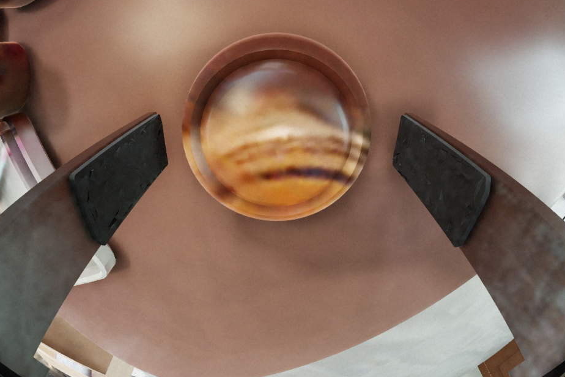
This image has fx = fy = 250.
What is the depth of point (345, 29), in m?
0.099
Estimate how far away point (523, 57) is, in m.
0.096
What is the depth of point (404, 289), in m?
0.156
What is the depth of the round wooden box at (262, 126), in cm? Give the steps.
Real size: about 6.0 cm
Opposite edges: (181, 126), (371, 126)
Size in the image = 371 - 181 = 190 px
Distance from the camera = focal length * real size / size in the image = 250 * 6.0 / 190 = 7.9 cm
